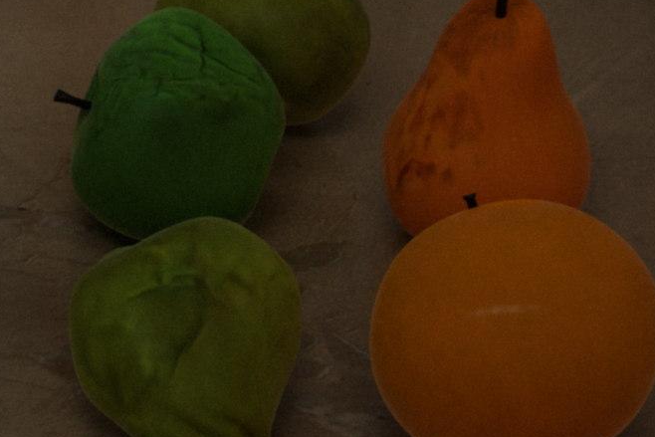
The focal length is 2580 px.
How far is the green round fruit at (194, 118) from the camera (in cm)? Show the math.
Actual size ≈ 7.0 cm
Opposite edges: (87, 210), (259, 63)
Size in the image = √((259 − 87)² + (210 − 63)²) = 226 px
Depth = focal length × actual size / size in the image = 2580 × 7.0 / 226 = 79.9 cm
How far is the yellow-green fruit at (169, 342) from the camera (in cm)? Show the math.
Actual size ≈ 6.4 cm
Opposite edges: (68, 318), (291, 371)
Size in the image = √((291 − 68)² + (371 − 318)²) = 229 px
Depth = focal length × actual size / size in the image = 2580 × 6.4 / 229 = 72.1 cm
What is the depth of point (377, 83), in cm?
91.6
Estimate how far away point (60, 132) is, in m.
0.874
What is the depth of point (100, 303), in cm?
70.1
